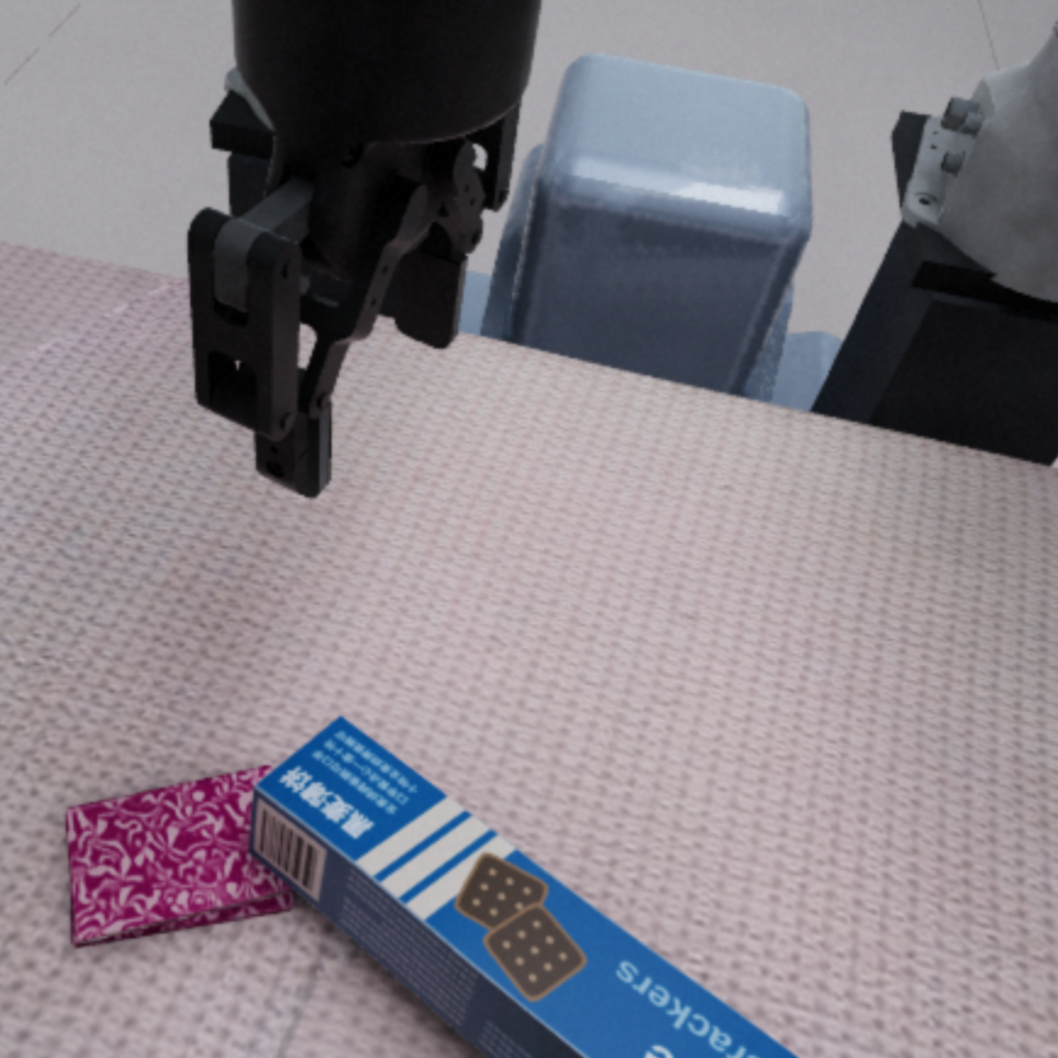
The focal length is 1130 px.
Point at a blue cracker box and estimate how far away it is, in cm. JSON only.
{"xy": [491, 920], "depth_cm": 39.9}
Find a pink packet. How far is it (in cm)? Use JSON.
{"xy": [162, 861], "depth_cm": 45.5}
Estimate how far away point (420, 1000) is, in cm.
43.5
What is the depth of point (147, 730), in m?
0.50
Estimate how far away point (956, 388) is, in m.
0.82
